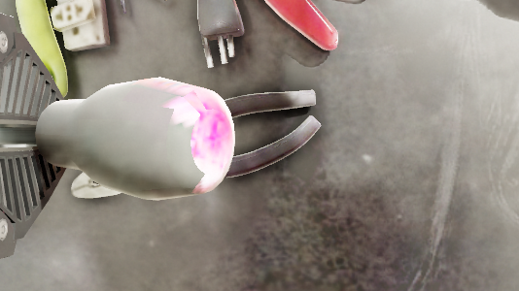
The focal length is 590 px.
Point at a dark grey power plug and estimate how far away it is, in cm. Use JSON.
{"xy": [212, 23], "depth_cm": 37.9}
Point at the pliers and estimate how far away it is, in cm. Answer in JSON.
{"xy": [256, 161], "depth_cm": 38.3}
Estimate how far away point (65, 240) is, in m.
0.403
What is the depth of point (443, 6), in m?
0.392
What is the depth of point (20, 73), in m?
0.165
